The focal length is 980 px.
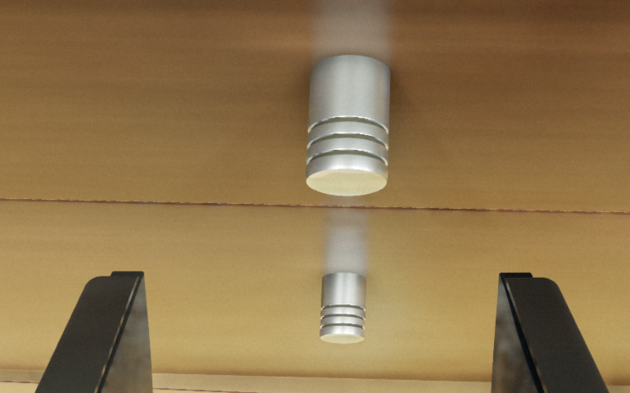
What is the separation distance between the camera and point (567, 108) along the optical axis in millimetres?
153

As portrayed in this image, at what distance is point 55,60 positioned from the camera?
0.143 m

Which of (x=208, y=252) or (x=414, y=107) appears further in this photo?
(x=208, y=252)

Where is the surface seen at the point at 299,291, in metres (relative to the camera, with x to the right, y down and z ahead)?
(-0.004, 0.027, 0.274)

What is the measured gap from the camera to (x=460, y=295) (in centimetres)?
27.2

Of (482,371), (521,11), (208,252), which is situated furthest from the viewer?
(482,371)

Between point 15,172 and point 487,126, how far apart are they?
91mm

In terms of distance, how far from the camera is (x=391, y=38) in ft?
0.437

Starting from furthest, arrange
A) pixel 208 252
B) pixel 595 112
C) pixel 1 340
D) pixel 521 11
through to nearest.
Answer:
pixel 1 340
pixel 208 252
pixel 595 112
pixel 521 11

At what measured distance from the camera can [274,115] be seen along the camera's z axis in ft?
0.522

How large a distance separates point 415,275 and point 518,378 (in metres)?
0.154

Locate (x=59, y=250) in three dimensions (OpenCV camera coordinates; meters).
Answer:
(-0.064, 0.014, 0.242)

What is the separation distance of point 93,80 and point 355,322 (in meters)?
0.122

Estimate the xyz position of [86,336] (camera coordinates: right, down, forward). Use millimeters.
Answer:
(-23, 14, 100)

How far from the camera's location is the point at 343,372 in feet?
1.310

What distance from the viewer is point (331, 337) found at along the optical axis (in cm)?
25.3

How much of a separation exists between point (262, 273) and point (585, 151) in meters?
0.110

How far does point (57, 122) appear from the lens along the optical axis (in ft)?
0.540

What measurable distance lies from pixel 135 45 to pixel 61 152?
4.8cm

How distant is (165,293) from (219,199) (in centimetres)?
8.8

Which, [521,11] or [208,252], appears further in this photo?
[208,252]

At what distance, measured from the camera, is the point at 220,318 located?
0.309 m

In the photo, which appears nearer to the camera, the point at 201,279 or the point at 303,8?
the point at 303,8
